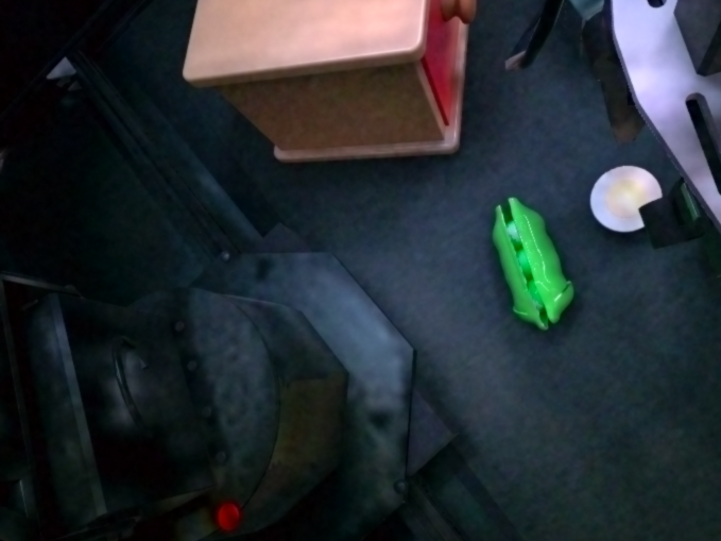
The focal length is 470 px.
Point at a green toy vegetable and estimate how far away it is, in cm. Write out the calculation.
Position in the image: (513, 254)
Endpoints: (495, 217), (534, 323)
Span in the image = √((534 − 495)² + (323 − 217)²) = 113 px
Actual span ≈ 7.2 cm
Distance = focal length × actual span / span in the image = 470 × 7.2 / 113 = 29.9 cm
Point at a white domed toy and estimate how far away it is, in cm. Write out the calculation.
Position in the image: (621, 214)
Endpoints: (605, 227), (642, 168)
Span in the image = √((642 − 605)² + (227 − 168)²) = 70 px
Actual span ≈ 4.0 cm
Distance = focal length × actual span / span in the image = 470 × 4.0 / 70 = 26.9 cm
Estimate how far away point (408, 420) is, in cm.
26.7
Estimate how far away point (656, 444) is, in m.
0.27
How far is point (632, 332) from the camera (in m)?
0.28
